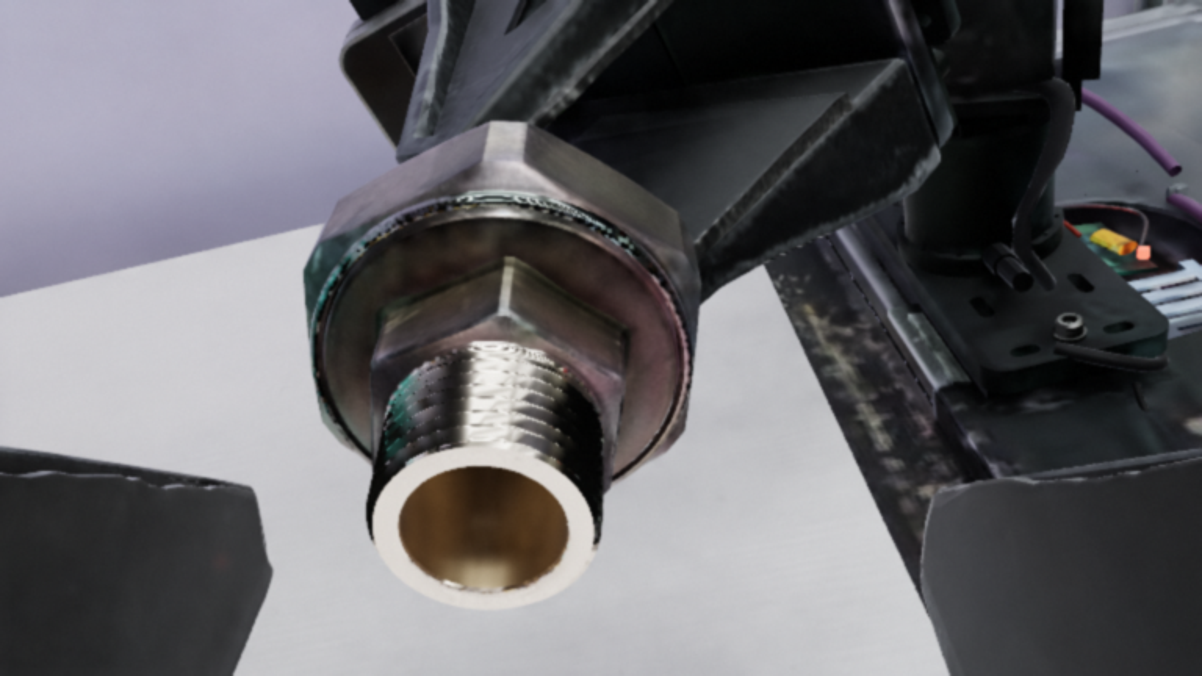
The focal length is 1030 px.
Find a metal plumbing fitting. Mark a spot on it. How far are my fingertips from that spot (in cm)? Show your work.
Where the fingertips would meet: at (586, 472), depth ≈ 10.9 cm
Metal plumbing fitting: at (521, 263), depth ≈ 9.7 cm
Forward = object depth - fingertip depth = 9.7 - 10.9 = -1.2 cm
Right of the fingertips ≈ -0.6 cm
Down from the fingertips ≈ -2.1 cm
Distance = sqrt(forward^2 + right^2 + down^2) = sqrt((-1.2)^2 + (-0.6)^2 + (-2.1)^2) = 2.5 cm
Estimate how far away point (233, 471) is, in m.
0.471
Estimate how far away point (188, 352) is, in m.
0.584
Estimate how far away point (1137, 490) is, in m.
0.069
